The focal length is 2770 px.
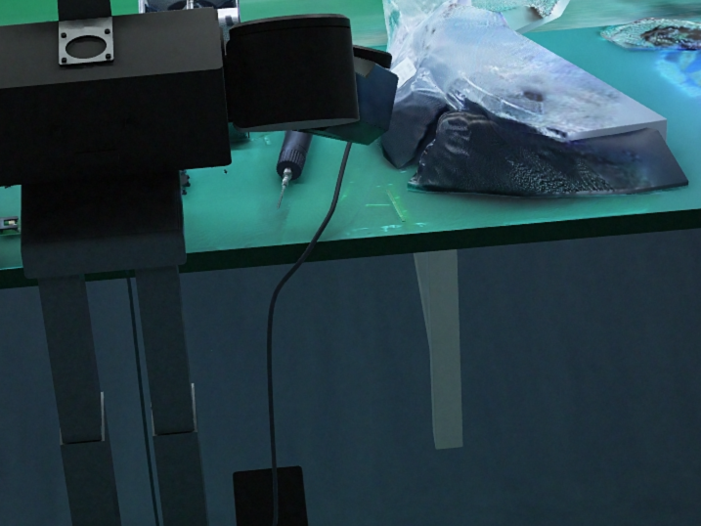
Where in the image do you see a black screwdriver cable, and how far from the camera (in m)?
(271, 423), 3.579 m

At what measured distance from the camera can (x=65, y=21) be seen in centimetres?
271.8

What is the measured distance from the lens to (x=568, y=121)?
333.1 cm

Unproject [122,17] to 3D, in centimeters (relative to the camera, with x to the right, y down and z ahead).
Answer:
(-22.4, -24.2, 272.4)

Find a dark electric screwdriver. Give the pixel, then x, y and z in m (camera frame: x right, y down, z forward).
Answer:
[298, 143], at (-0.063, -0.146, 3.389)

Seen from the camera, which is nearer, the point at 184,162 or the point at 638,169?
the point at 184,162

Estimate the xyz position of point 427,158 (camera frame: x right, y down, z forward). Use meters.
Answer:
(0.093, -0.126, 3.346)

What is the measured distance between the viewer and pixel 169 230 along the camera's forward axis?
264.6 centimetres

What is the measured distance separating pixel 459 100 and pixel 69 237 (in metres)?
0.83

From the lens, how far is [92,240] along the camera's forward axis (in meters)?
2.64

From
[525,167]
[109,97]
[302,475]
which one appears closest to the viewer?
[109,97]

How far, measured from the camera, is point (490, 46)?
338.1cm

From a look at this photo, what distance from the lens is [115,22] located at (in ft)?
8.91

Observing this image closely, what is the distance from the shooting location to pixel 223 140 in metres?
2.70

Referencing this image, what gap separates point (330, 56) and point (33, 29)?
11.56 inches

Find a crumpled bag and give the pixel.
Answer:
(676, 40)

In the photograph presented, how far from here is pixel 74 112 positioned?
266.5 cm

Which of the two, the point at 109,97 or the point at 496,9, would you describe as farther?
the point at 496,9

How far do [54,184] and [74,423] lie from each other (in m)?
0.25

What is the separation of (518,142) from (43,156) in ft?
2.63
